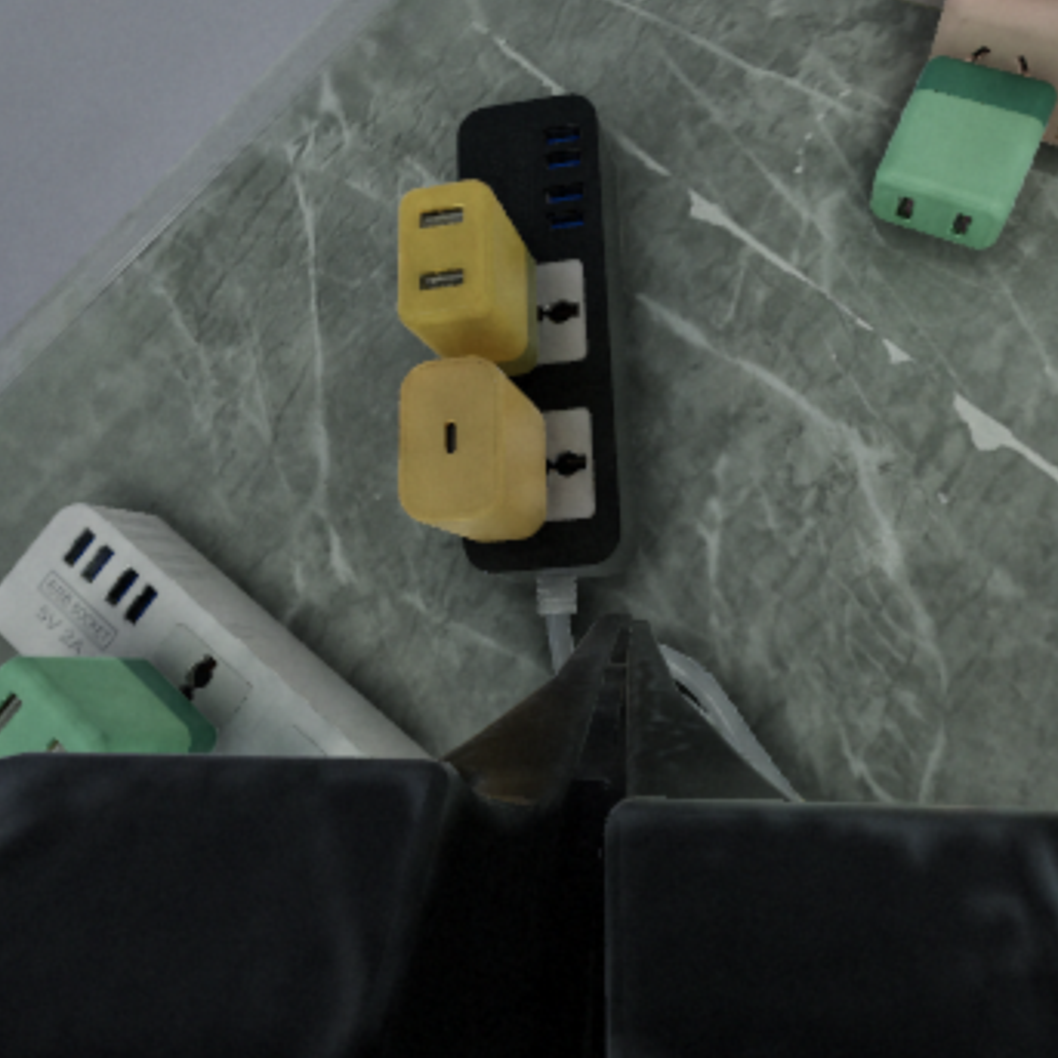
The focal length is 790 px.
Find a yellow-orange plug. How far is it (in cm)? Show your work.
Pixel: (454, 454)
Opposite edges: (471, 355), (471, 539)
Size in the image = 539 − 355 = 184 px
Actual size ≈ 5.0 cm
Distance from the camera = focal length × actual size ÷ size in the image = 790 × 5.0 ÷ 184 = 21.5 cm
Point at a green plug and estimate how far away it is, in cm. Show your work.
Pixel: (963, 180)
Opposite edges: (900, 122), (1024, 175)
Size in the image = √((1024 − 900)² + (175 − 122)²) = 135 px
Actual size ≈ 4.0 cm
Distance from the camera = focal length × actual size ÷ size in the image = 790 × 4.0 ÷ 135 = 23.4 cm
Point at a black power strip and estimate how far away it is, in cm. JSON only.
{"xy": [590, 470], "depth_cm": 23.6}
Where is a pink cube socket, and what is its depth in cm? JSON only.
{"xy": [1016, 16], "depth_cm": 22.3}
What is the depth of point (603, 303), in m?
0.247
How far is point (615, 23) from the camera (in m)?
0.305
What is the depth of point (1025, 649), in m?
0.237
